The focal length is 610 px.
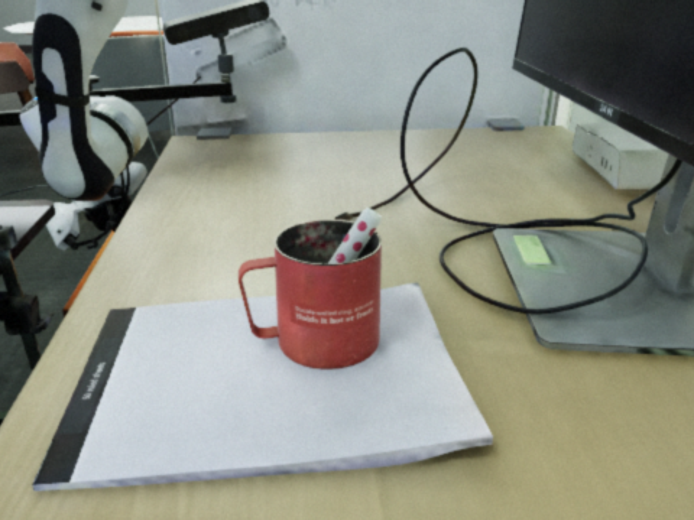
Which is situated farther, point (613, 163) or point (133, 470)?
point (613, 163)

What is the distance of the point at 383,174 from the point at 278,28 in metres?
0.368

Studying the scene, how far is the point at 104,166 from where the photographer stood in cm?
82.7

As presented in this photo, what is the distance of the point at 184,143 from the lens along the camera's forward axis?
108.4 cm

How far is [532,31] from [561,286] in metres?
0.313

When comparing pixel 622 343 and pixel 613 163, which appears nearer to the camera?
pixel 622 343

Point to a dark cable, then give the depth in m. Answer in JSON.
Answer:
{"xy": [404, 162], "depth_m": 0.695}

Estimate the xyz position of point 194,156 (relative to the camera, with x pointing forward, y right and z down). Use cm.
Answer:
(101.4, -25.5, -17.3)

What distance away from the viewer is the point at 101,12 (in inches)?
28.57

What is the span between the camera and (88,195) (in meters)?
0.836

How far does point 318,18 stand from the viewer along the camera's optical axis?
3.567 ft

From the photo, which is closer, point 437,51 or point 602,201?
point 602,201

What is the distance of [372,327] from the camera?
48.3 cm

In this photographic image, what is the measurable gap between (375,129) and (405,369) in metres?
0.785

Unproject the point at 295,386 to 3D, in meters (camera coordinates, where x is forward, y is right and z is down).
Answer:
(0.461, -0.039, 0.096)

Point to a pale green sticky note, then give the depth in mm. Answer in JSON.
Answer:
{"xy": [532, 244], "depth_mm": 681}

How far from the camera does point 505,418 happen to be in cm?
44.8

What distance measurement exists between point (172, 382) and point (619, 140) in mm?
715

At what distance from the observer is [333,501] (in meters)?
0.377

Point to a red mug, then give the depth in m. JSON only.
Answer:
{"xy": [337, 335], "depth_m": 0.466}
